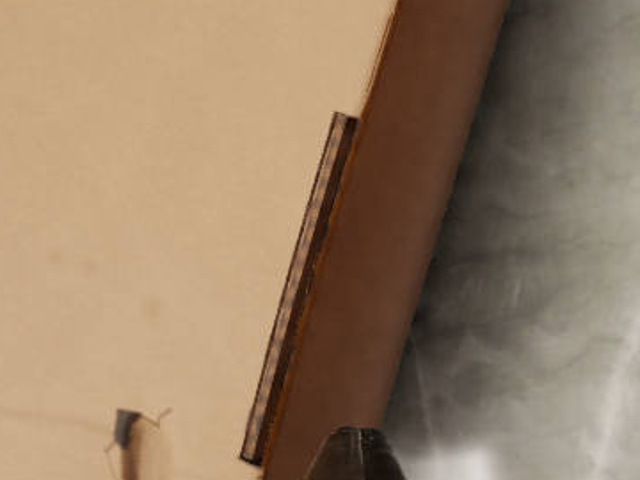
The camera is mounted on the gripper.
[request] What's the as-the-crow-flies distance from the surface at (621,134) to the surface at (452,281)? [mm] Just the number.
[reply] 49
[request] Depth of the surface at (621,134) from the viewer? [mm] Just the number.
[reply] 206
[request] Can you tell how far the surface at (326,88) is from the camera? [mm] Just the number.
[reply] 165
